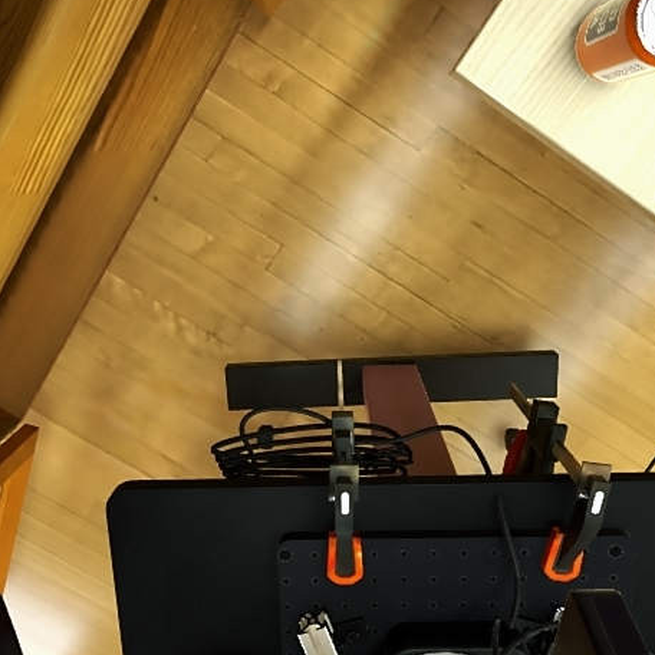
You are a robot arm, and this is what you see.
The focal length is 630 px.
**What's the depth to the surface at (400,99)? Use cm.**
115.4 centimeters.

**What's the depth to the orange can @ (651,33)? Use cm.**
38.2 centimeters.

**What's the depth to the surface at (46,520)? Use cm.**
140.1 centimeters.

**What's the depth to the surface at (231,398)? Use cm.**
121.3 centimeters.

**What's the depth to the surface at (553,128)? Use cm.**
49.4 centimeters.

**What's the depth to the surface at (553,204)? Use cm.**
120.1 centimeters.

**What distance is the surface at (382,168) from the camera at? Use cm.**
118.8 centimeters.

